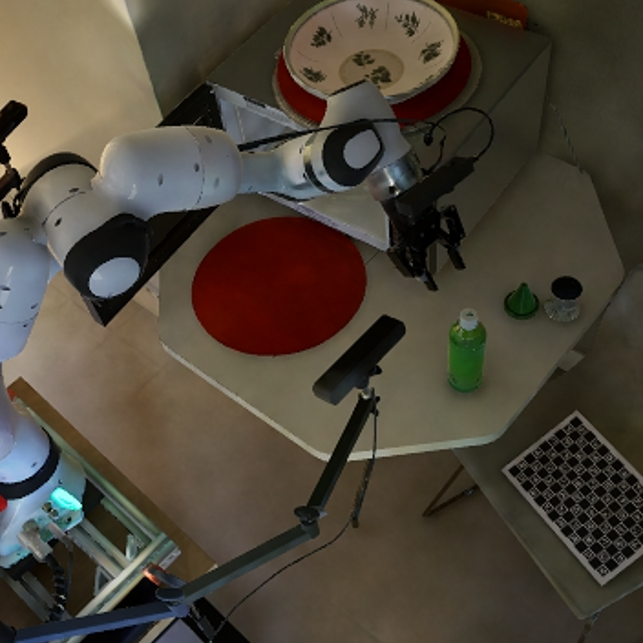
Prompt: how wide would u say the red round placemat at pixel (285, 291) is
Answer in a sentence.
Response: The real width of the red round placemat at pixel (285, 291) is 37 cm.

Prompt: What distance separates the green bottle at pixel (461, 351) from the camera? Answer in a sentence.
Response: In this image, the depth of the green bottle at pixel (461, 351) is roughly 150 cm.

